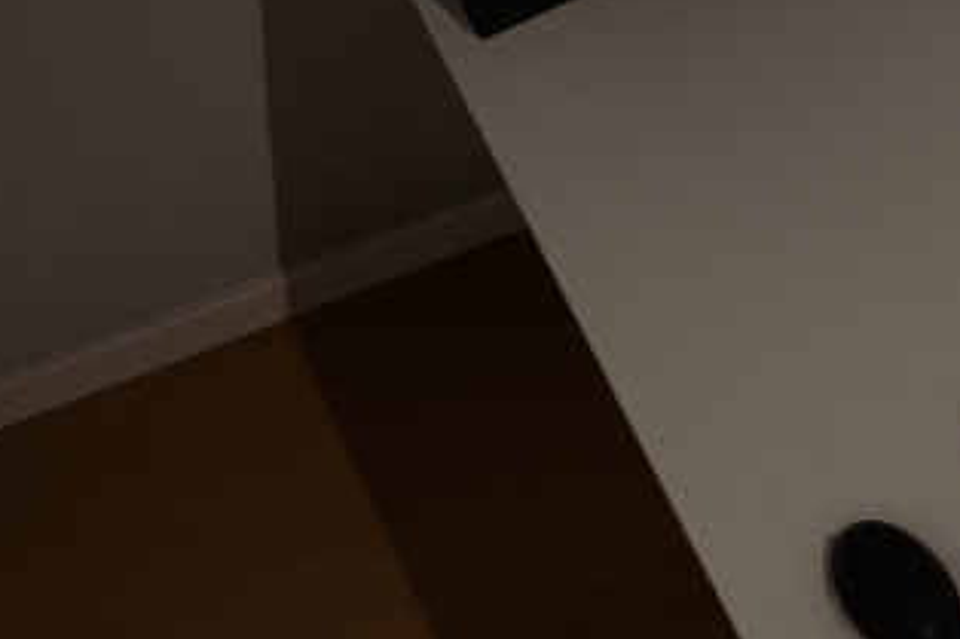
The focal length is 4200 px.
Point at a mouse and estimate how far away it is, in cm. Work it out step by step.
Position in the image: (918, 609)
Opposite edges: (859, 634), (936, 556)
Size in pixels = √((936 − 859)² + (634 − 556)²) = 110 px
Physical size ≈ 6.1 cm
Distance = focal length × physical size ÷ size in pixels = 4200 × 6.1 ÷ 110 = 232.9 cm
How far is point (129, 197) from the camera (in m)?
3.269
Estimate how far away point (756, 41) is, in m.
2.598
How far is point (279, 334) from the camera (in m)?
3.425
